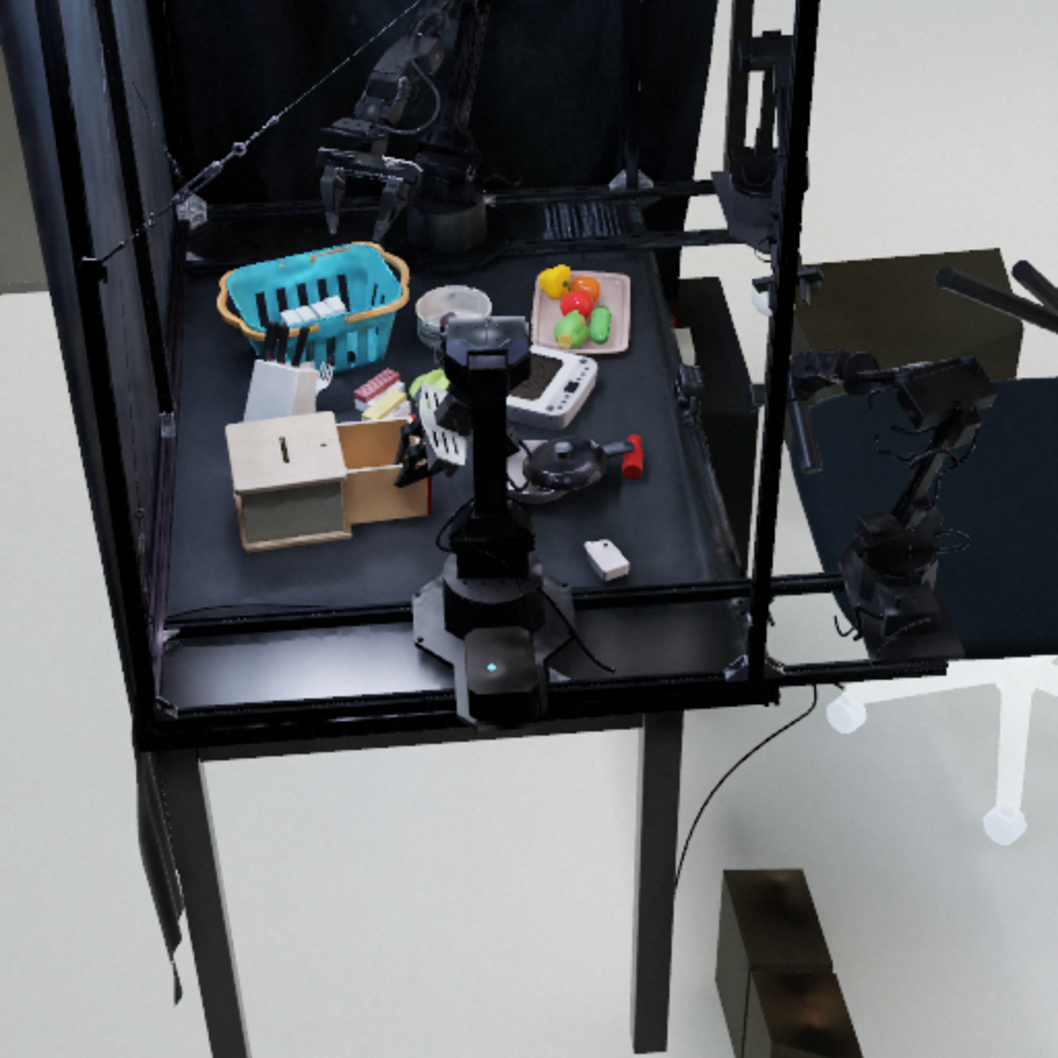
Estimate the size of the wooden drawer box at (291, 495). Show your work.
Real size ≈ 18.0 cm
Edges: (281, 417), (298, 545)
Apparent size = √((298 - 281)² + (545 - 417)²) = 129 px
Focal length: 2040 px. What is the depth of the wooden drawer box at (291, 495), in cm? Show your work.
Distance from the camera = focal length · real size / apparent size = 2040 · 18.0 / 129 = 284.7 cm
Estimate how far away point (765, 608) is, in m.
2.433
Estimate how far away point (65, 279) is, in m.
2.144
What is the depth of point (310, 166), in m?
3.408
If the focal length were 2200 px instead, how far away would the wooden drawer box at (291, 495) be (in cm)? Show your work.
Distance from the camera = focal length · real size / apparent size = 2200 · 18.0 / 129 = 307.0 cm
